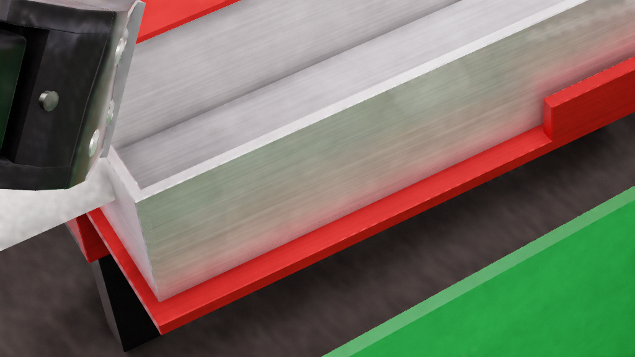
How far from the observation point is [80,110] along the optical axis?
0.25 m

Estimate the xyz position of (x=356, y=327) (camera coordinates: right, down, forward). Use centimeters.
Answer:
(1.2, 4.4, 51.4)

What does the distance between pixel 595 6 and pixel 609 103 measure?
30 millimetres

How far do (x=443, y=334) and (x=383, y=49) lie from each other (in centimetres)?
8.4

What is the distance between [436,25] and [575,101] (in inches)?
2.04

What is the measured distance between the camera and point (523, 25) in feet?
1.36

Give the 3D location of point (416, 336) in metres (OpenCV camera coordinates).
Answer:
(0.024, 0.038, 0.416)

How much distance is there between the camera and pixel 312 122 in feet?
1.31

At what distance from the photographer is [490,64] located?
1.365 ft

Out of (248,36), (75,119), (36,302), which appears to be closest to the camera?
(75,119)

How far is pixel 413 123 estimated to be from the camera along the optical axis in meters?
0.42

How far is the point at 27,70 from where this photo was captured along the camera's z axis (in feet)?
0.81

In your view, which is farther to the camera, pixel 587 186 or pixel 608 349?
pixel 587 186

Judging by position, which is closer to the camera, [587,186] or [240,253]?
[240,253]

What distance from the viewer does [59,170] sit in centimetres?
25.4

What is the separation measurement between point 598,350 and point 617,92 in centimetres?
7.1

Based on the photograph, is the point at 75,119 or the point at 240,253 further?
the point at 240,253

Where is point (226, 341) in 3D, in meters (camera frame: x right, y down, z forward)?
(-0.027, 0.048, 0.515)

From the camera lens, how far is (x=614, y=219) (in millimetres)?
432

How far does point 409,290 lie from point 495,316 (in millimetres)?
95

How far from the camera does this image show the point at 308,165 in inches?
16.03

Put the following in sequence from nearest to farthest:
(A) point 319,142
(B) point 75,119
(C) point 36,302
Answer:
(B) point 75,119 → (A) point 319,142 → (C) point 36,302

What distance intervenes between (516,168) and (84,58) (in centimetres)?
31.8
